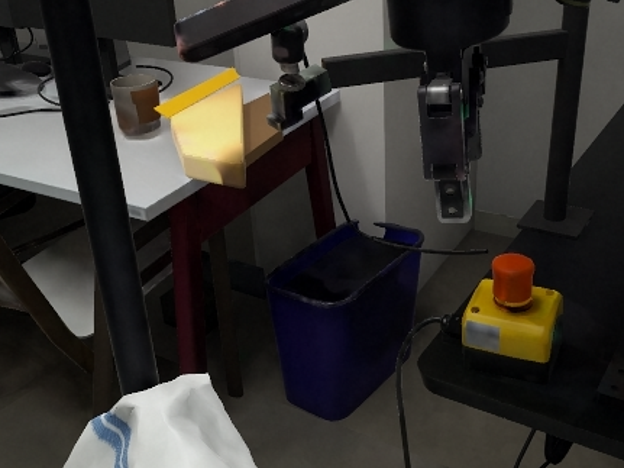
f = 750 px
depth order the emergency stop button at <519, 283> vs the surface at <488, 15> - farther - the emergency stop button at <519, 283>
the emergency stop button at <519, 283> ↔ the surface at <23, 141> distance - 1.36m
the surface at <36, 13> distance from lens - 1.94m
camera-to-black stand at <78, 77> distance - 0.42m
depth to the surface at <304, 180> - 2.07m
